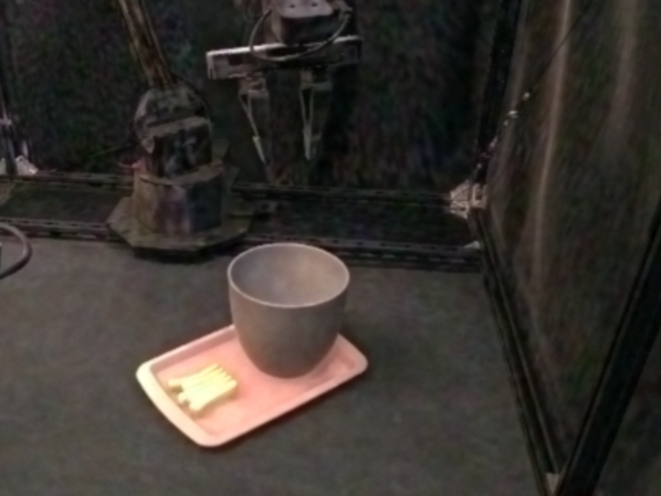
1. From this vantage point, how far off is pixel [472, 292], in cm? Reply in plain English.
Pixel [472, 292] has a depth from the camera of 90.0 cm.
2. the depth at the grey container at [307, 315], in cm? Reply in plain English.
The depth of the grey container at [307, 315] is 65.8 cm.
3. Find the depth of the yellow fries at [223, 386]. Use cm. Reply in plain English.
The distance between the lens and the yellow fries at [223, 386] is 68.4 cm.
4. 40 cm: is pixel [509, 309] farther than that from the camera? Answer yes or no.
yes
5. Estimate the real-world distance between the yellow fries at [223, 386] and the grey container at [307, 315]. Use cm. Reply in plain English.
The estimated distance from the grey container at [307, 315] to the yellow fries at [223, 386] is 11.8 cm.
6. distance from camera to pixel [655, 325], in cm? Reply in plain English.
From the viewpoint of this photo, pixel [655, 325] is 47.8 cm away.
7. hey which is further back, pixel [48, 490] or pixel [582, 246]
Reply in plain English.
Of pixel [48, 490] and pixel [582, 246], the camera is farther from pixel [582, 246].
8. How distant is pixel [264, 193] from pixel [472, 292], in cm? Reply in plain English.
Going straight from pixel [472, 292] to pixel [264, 193] covers 37.9 cm.
